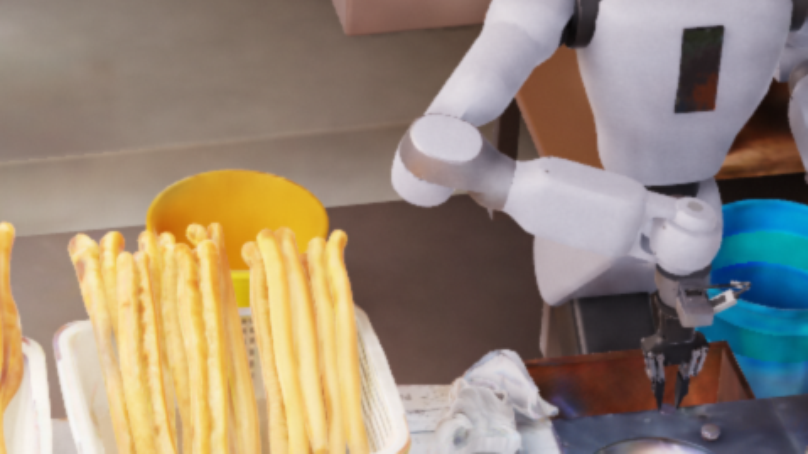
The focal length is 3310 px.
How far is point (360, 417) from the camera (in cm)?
435.7
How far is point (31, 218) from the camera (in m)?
6.192
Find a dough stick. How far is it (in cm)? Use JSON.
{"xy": [294, 383], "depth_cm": 437.7}
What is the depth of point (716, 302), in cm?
444.3
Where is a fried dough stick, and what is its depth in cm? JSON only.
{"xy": [96, 274], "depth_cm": 446.2}
